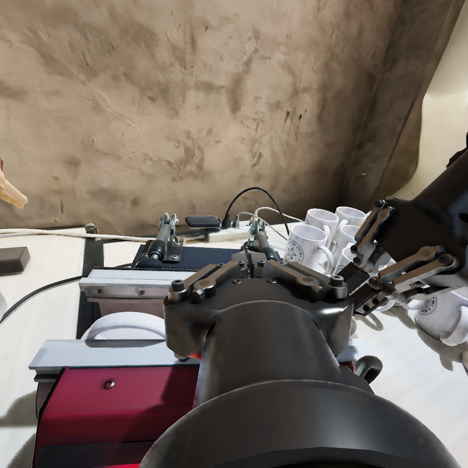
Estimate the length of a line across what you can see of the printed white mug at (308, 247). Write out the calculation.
Physical size ≈ 10.1 cm
Endpoints: (287, 241), (331, 254)
Size in pixels = √((331 - 287)² + (254 - 241)²) = 46 px
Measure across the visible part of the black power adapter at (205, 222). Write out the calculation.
Physical size ≈ 9.5 cm
Endpoints: (185, 222), (221, 222)
Size in pixels = 221 - 185 = 36 px
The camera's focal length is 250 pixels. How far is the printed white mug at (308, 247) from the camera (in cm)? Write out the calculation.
Distance from the camera = focal length · physical size / size in pixels = 250 · 10.1 / 46 = 54.9 cm
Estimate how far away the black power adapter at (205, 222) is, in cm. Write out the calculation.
Distance from the camera = focal length · physical size / size in pixels = 250 · 9.5 / 36 = 66.0 cm
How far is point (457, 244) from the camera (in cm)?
16.5
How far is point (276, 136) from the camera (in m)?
0.849
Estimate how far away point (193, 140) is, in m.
0.728
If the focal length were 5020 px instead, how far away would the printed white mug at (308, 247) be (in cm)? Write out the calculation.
Distance from the camera = focal length · physical size / size in pixels = 5020 · 10.1 / 46 = 1102.2 cm
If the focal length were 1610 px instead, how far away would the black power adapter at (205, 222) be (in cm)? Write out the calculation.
Distance from the camera = focal length · physical size / size in pixels = 1610 · 9.5 / 36 = 424.9 cm
